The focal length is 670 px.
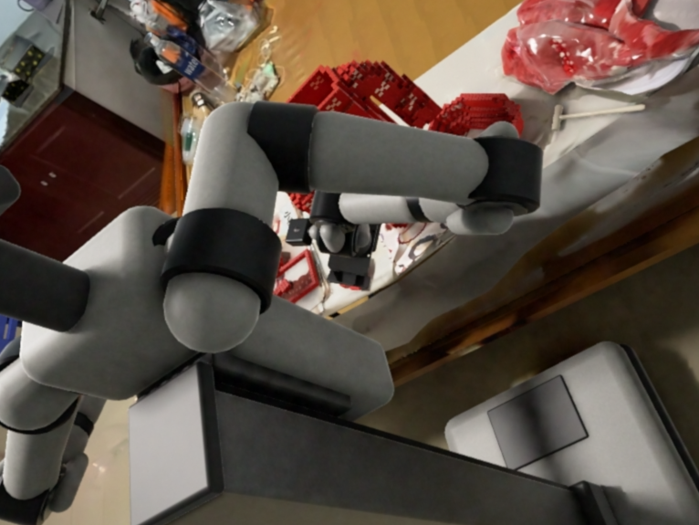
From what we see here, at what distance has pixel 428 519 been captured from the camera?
2.742 feet

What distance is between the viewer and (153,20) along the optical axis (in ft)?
8.598

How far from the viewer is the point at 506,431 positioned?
1.518 metres

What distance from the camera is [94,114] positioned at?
2.578 metres

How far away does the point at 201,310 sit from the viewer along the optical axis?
1.771 ft

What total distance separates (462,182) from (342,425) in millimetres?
335

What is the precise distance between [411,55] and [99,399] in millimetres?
1247

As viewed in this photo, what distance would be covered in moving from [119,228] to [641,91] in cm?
78.1

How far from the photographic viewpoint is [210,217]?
56.9cm

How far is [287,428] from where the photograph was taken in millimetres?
706

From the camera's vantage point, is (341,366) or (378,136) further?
(341,366)

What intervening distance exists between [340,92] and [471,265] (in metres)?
0.423

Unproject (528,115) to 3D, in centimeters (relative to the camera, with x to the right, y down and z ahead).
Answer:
(30.8, -25.2, 113.8)

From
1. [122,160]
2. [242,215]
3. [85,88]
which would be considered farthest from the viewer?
[122,160]

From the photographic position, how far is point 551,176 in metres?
1.090

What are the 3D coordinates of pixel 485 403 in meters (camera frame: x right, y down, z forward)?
(0.325, 0.334, 1.595)

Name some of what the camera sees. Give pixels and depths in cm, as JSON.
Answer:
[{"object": "crumpled bag", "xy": [224, 36], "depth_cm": 238.6}, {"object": "clear water bottle", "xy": [203, 80], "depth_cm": 224.5}]
